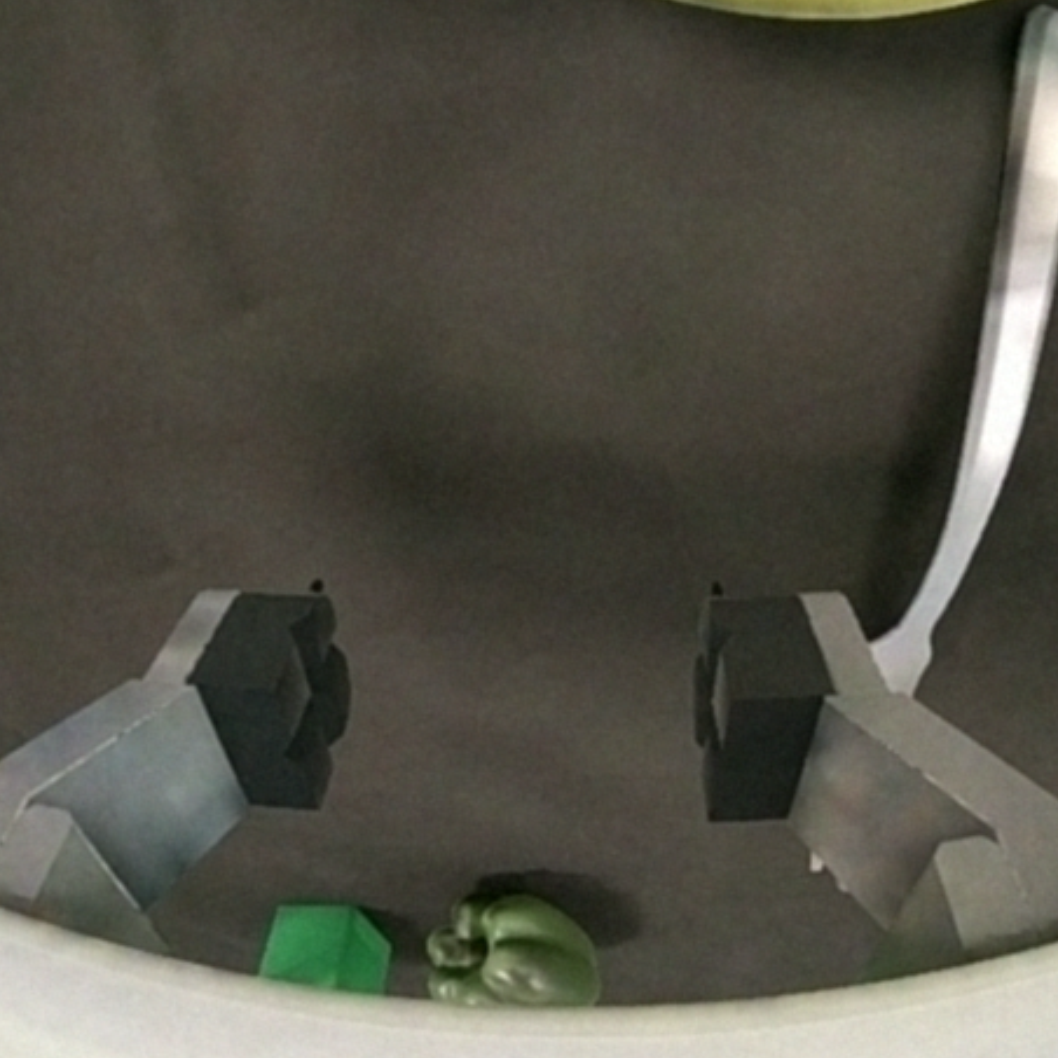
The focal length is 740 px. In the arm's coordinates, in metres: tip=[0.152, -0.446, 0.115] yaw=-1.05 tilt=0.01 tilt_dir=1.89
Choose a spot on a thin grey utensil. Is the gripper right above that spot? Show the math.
Thin grey utensil: at (991, 445)
Where the gripper would land: (543, 423)
Gap right in the image ≈ 0.082 m
Gap up in the image ≈ 0.001 m
Image right, in the arm's axes = (cos(yaw), sin(yaw)) = (cos(-1.05), sin(-1.05)) = (0.498, -0.867)
Image up, in the arm's axes = (-sin(yaw), cos(yaw)) = (0.867, 0.498)
Move = gap right · image right + gap up · image up = 0.082 · (0.498, -0.867) + 0.001 · (0.867, 0.498) = (0.042, -0.071) m
Goal = tip + move = (0.152, -0.446) + (0.042, -0.071) = (0.194, -0.517) m
Length of the move = √(0.042² + (-0.071)²) = 0.082 m
Lined up (within 0.02 m)? 0.082 ≥ 0.02, so no
